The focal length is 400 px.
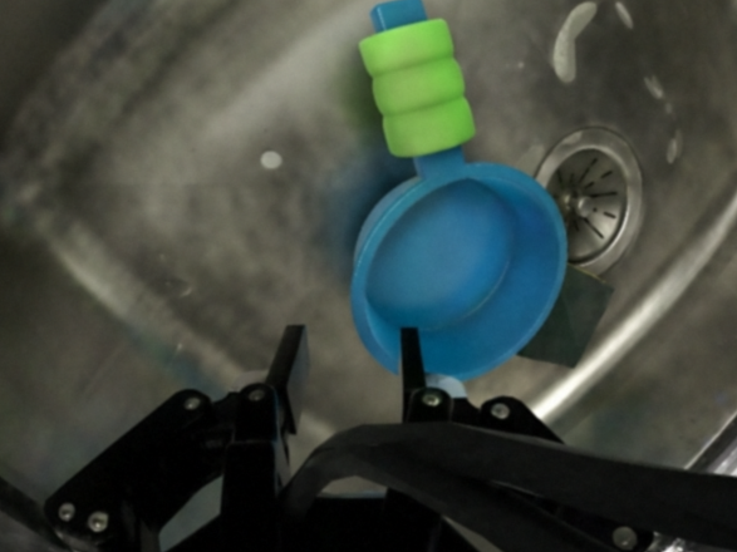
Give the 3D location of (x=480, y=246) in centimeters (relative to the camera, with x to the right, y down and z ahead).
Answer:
(6.7, -1.8, 23.1)

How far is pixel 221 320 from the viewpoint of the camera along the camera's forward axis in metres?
0.219

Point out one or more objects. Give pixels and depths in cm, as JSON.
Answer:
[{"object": "blue container", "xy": [440, 257], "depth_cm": 22.8}]

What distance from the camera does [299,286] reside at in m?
0.220

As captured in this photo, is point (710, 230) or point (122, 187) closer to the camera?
point (122, 187)

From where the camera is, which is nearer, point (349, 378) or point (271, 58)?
point (271, 58)

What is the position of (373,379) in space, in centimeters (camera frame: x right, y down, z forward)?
(0.3, 6.9, 25.8)

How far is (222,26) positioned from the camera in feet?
0.507

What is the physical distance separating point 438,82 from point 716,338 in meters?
0.288

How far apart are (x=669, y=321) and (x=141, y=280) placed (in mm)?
387

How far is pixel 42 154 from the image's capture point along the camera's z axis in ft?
0.496

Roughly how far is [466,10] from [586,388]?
289mm

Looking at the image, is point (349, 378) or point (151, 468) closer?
point (151, 468)

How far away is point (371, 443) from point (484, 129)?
19.5 cm

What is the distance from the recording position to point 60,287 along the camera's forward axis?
6.52 inches

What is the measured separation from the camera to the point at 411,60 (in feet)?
0.433

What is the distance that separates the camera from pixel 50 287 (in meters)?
0.160

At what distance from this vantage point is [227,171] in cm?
18.6
